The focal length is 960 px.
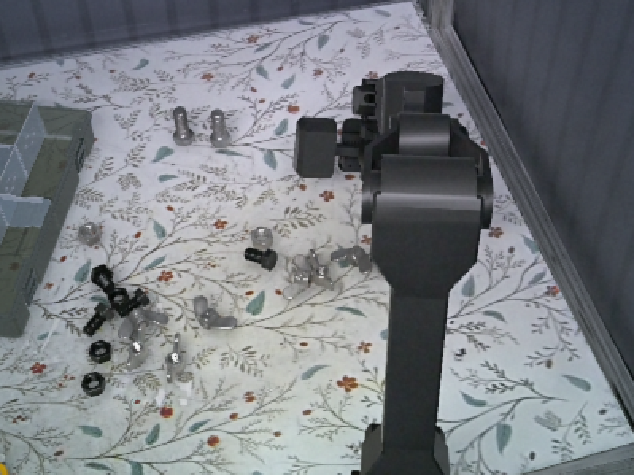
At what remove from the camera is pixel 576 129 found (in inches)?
39.20

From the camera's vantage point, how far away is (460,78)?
4.295 feet

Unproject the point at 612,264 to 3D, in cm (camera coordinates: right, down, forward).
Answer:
(30.4, 2.8, 98.0)

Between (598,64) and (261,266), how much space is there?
15.89 inches

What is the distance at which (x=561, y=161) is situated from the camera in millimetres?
1055

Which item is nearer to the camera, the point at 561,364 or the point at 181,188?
the point at 561,364

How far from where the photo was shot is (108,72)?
1.254 meters

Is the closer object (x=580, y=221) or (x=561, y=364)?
(x=561, y=364)

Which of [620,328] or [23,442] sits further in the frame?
[620,328]

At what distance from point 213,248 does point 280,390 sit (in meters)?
0.196

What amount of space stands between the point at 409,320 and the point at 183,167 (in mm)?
564

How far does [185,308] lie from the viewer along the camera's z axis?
1020 mm

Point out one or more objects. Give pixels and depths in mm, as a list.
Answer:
- silver fastener (172, 370): 945 mm
- silver screw (181, 135): 1159 mm

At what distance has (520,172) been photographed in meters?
1.205

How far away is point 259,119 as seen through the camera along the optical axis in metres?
1.196

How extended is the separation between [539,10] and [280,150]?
13.53 inches

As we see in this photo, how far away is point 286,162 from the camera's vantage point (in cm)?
115.0

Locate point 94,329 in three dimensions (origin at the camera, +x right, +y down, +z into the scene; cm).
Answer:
(-22.9, 9.5, 99.1)
